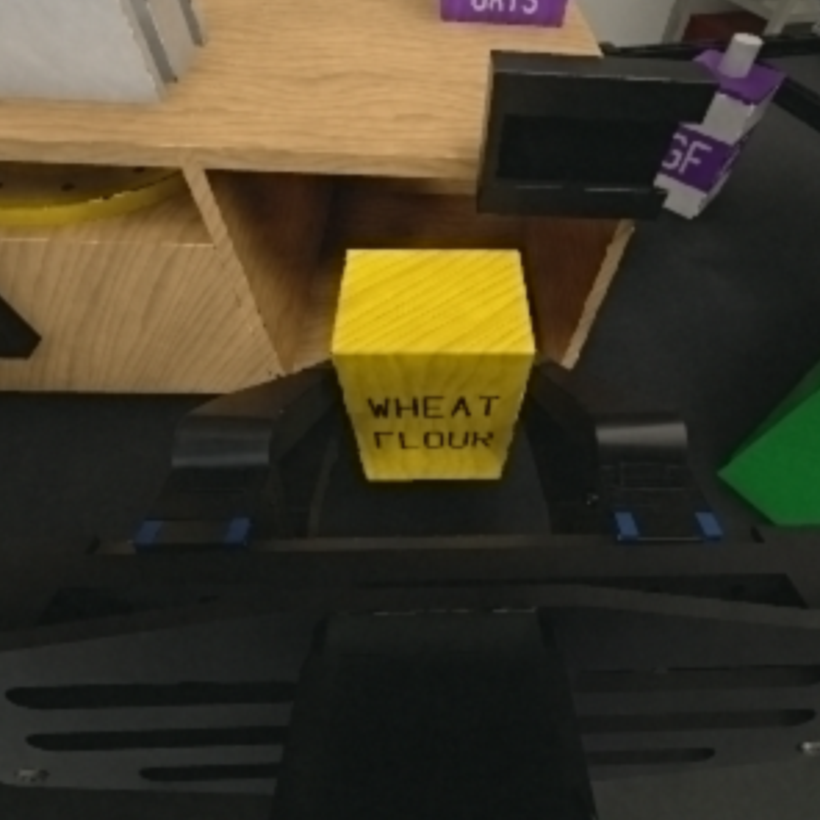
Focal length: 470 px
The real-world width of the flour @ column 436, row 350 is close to 49mm.
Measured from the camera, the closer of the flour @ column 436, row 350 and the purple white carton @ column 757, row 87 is the flour.
